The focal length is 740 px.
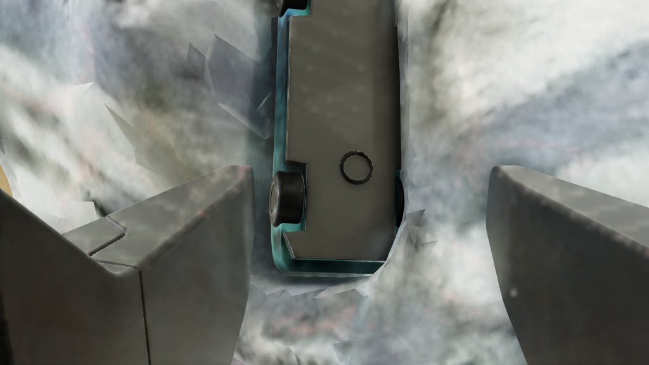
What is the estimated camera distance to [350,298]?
0.127 m

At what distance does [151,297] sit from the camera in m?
0.066

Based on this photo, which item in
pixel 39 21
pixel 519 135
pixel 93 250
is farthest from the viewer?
pixel 39 21

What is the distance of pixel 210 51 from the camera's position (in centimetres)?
13.3

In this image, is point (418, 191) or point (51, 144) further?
point (51, 144)

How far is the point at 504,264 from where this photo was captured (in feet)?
0.338

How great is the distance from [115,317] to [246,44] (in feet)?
0.307

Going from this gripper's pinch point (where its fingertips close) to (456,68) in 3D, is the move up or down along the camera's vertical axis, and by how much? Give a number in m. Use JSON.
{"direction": "up", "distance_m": 0.023}

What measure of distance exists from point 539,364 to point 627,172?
1.49 inches

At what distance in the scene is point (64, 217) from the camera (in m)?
0.163

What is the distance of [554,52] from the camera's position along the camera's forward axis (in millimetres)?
123

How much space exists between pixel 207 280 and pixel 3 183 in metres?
0.169

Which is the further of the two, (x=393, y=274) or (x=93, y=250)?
(x=393, y=274)

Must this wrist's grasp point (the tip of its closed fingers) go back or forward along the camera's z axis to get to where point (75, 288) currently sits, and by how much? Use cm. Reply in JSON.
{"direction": "back", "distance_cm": 6.4}

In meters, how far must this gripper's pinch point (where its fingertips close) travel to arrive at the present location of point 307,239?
0.022

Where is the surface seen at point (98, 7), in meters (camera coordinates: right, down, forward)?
(-0.039, -0.030, 0.128)

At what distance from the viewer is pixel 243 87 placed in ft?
0.468

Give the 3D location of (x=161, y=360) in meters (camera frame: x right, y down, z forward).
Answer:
(-0.015, 0.017, 0.069)

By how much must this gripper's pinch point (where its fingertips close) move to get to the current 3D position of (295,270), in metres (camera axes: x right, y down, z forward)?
(-0.013, 0.013, 0.021)

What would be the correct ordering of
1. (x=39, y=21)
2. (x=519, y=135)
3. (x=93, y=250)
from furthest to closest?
(x=39, y=21) → (x=519, y=135) → (x=93, y=250)

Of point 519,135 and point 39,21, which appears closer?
point 519,135

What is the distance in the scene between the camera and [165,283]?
0.069 metres

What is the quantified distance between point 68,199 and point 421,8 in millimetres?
85

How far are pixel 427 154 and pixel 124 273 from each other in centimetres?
8.1

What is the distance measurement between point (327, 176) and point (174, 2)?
0.135 ft

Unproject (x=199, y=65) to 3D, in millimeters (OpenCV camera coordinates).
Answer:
(-22, -21, 131)

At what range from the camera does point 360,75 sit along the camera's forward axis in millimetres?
142
